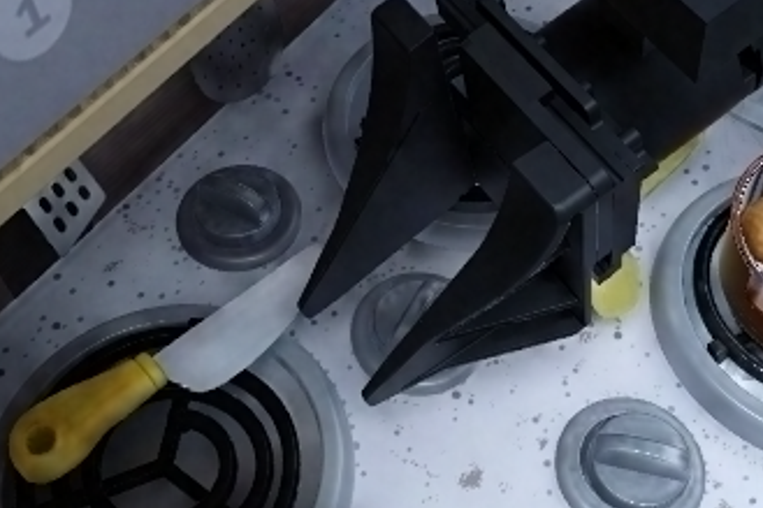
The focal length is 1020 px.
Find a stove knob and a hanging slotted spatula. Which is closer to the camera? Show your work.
Stove knob: pixel (643, 448), depth ~ 35.5 cm
Hanging slotted spatula: pixel (93, 200), depth ~ 39.8 cm
Comparison: 35.5 < 39.8
Closer to the camera: stove knob
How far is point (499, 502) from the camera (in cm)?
36.7
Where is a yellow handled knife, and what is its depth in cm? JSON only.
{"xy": [35, 444], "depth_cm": 35.3}
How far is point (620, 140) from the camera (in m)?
0.27
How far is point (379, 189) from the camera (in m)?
0.33
